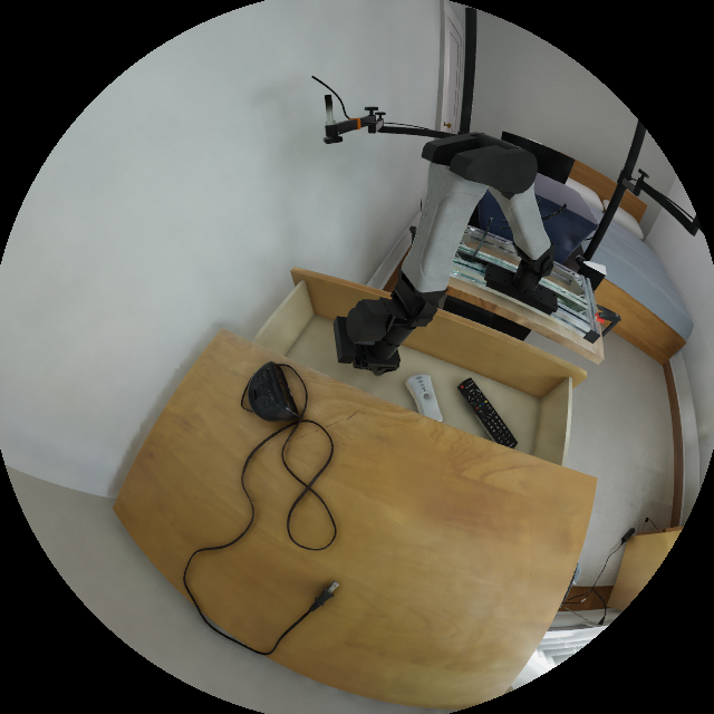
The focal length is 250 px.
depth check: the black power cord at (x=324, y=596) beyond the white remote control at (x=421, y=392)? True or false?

False.

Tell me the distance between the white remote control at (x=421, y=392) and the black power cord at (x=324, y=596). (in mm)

Approximately 461mm.

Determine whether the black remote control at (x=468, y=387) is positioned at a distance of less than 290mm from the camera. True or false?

False.

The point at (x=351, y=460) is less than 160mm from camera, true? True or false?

False.

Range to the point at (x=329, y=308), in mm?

Approximately 702mm.

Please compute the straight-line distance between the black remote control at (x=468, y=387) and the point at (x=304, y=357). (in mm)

Approximately 437mm.

